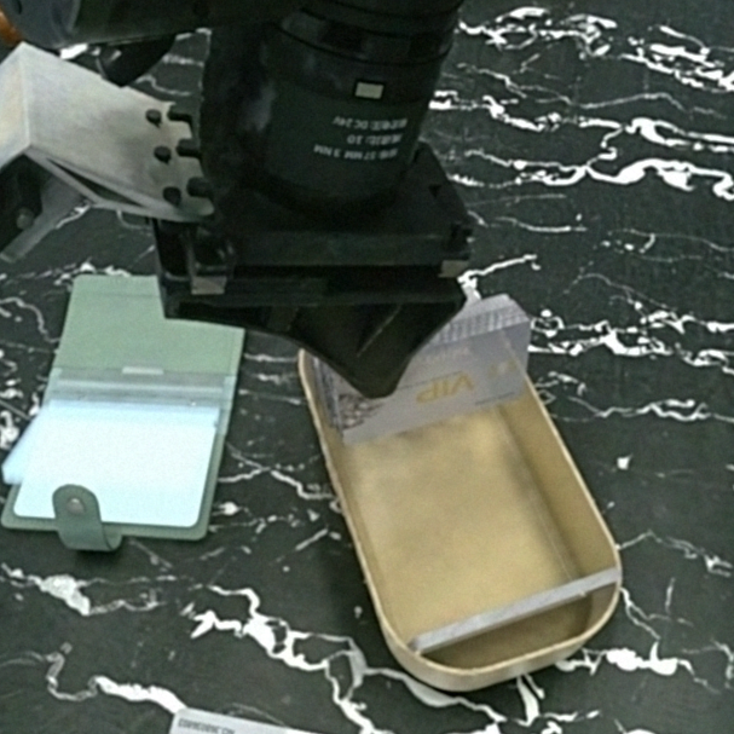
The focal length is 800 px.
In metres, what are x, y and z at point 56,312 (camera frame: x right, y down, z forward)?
(-0.184, -0.032, 0.469)

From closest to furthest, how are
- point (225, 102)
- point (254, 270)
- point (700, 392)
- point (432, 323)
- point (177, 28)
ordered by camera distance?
point (177, 28) < point (225, 102) < point (254, 270) < point (432, 323) < point (700, 392)

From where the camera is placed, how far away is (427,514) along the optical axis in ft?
1.267

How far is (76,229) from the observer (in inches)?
20.01

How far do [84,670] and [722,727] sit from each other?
27.5 centimetres

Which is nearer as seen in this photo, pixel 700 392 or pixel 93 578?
pixel 93 578

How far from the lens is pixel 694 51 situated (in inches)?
23.21

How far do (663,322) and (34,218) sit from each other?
34.8 cm

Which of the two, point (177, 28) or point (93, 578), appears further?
point (93, 578)

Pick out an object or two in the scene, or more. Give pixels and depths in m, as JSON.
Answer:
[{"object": "green card holder", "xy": [129, 382], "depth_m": 0.434}]

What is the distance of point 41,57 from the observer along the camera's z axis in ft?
0.775

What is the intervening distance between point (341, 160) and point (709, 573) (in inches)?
10.51

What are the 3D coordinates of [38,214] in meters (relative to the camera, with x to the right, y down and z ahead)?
(-0.089, -0.041, 0.216)

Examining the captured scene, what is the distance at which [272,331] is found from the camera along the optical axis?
260mm

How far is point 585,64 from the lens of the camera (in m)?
0.585

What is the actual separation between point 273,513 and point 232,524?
2.1cm

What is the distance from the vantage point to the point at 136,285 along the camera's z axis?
46.2 cm

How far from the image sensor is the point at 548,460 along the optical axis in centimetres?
37.4
